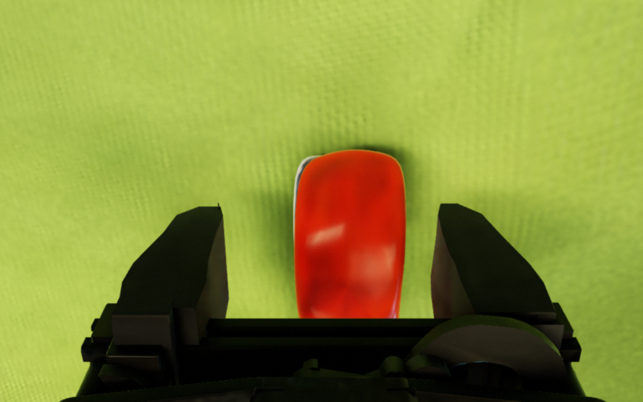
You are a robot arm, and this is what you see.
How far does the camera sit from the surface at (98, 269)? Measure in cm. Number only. 20.7
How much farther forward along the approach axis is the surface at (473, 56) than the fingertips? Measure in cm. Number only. 1.9
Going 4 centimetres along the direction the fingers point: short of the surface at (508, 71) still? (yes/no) no
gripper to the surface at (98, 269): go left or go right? left
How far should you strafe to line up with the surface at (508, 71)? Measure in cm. right by 4.6
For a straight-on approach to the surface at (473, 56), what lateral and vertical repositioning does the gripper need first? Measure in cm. right by 3.7, up by 4.5
